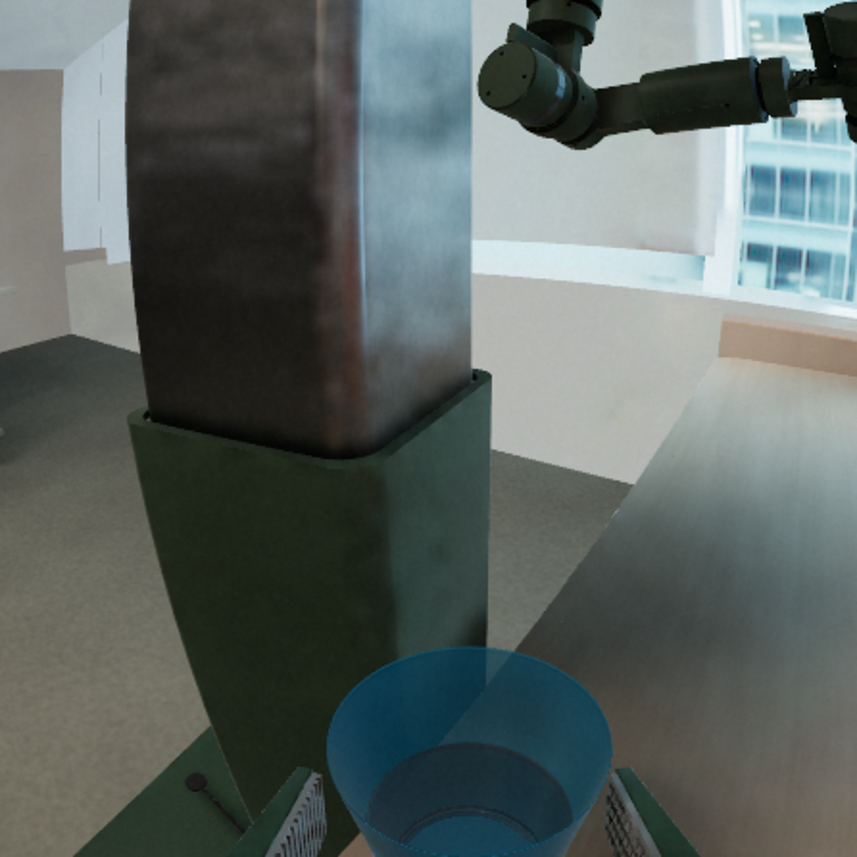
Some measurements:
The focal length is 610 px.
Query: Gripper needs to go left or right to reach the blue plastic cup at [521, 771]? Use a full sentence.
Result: To reach the blue plastic cup at [521, 771], the hand has to go right.
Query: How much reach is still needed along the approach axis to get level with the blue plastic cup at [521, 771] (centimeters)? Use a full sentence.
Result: The gripper's remaining advance to be level with the blue plastic cup at [521, 771] is 1.6 centimeters.
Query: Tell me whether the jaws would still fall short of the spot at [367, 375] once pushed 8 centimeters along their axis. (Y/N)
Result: N
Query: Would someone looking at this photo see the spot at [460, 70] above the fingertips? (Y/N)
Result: Y.
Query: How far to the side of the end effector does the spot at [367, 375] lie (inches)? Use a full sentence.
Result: Compared with the fingertips, the spot at [367, 375] sits off to the side by 1.4 inches left.
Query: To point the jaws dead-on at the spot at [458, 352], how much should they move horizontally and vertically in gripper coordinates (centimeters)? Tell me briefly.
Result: It's 0.4 centimeters left and 16.3 centimeters up.
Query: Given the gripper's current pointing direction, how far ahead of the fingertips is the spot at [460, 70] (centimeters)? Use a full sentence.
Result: The approach depth from the fingertips to the spot at [460, 70] is about 5.5 centimeters.
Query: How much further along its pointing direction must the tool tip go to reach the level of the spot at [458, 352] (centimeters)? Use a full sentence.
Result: In the pointing direction, the distance still to close between the jaws and the spot at [458, 352] is 11.4 centimeters.
